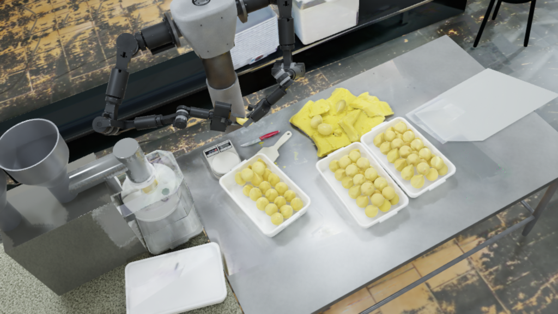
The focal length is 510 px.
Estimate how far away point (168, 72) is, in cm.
377.7
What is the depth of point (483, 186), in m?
2.357
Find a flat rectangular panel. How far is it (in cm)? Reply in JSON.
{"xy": [450, 112], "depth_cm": 263.1}
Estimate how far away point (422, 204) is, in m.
2.331
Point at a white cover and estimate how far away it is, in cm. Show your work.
Position in the image: (195, 282)
Edges: (125, 294), (223, 269)
Size in pixels = sqrt((223 - 125)^2 + (294 - 269)^2) = 101 px
Real size ≈ 42.1 cm
Depth = focal length * real size / size in pixels = 510 * 42.1 / 101 = 212.6 cm
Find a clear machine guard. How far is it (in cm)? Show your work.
Position in the image: (144, 214)
Edges: (120, 208), (184, 176)
Size in pixels = sqrt((184 - 120)^2 + (208 - 176)^2) = 72 px
Real size ≈ 28.9 cm
Depth = focal length * real size / size in pixels = 510 * 28.9 / 72 = 204.7 cm
